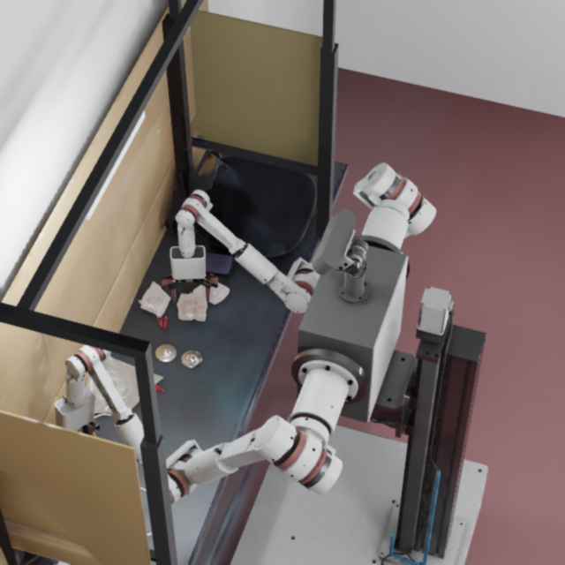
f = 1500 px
Which is the more distant of the translucent bag seen at (192, 302) and point (337, 340)?
The translucent bag seen at (192, 302).

Give me the range from the camera to point (281, 281). In cm, please.
Around 367 cm.

What's the z-distance of point (466, 267) from the camera? In cm, please.
Around 497 cm.

